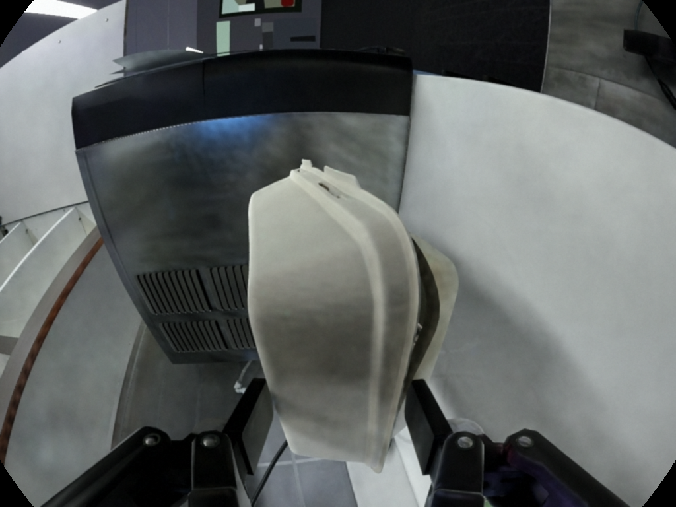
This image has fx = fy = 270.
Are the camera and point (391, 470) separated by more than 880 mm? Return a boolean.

False

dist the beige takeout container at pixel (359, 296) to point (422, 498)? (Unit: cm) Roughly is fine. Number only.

51

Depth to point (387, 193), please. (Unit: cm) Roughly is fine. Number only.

37

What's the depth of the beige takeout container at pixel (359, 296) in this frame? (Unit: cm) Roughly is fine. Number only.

8

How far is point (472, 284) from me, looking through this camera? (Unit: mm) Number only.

238

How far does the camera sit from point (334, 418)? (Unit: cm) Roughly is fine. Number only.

10

